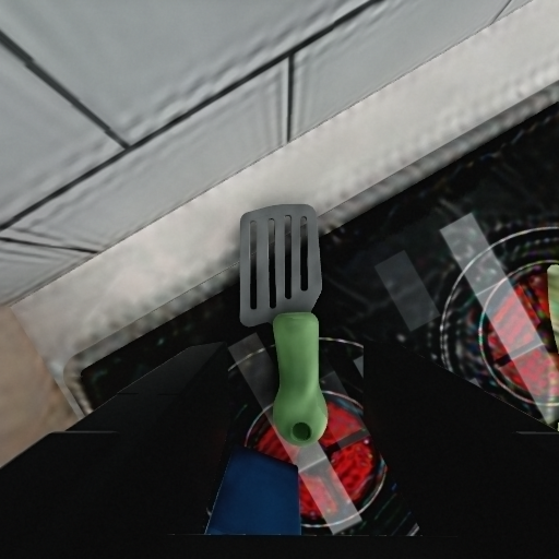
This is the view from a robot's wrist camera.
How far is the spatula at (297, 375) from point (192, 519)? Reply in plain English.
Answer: The distance from the spatula at (297, 375) to point (192, 519) is 1.7 inches.
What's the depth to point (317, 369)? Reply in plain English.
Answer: In camera coordinates, point (317, 369) has a depth of 3.0 inches.
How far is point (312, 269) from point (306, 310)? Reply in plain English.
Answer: Point (306, 310) lies at a distance from point (312, 269) of about 0.6 inches.
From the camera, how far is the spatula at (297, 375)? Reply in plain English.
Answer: From where the picture was taken, the spatula at (297, 375) is about 2.8 inches away.
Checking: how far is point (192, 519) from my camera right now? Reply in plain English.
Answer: In this image, the depth of point (192, 519) is roughly 1.4 inches.
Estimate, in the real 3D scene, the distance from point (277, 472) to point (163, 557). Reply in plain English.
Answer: Straight-line distance, point (277, 472) to point (163, 557): 3.1 inches.
